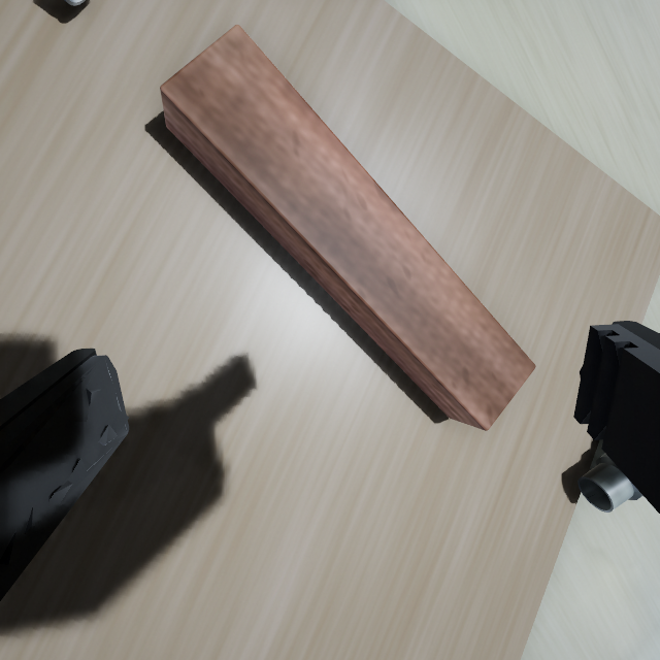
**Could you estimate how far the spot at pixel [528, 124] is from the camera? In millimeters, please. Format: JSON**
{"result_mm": 234}

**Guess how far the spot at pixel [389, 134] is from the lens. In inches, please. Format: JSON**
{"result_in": 8.2}

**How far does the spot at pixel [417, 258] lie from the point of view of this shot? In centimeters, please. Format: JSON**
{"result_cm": 18.0}

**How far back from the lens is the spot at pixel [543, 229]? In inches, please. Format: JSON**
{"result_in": 9.3}

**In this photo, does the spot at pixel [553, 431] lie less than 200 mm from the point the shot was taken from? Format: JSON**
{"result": false}

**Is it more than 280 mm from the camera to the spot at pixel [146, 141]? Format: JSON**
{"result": false}

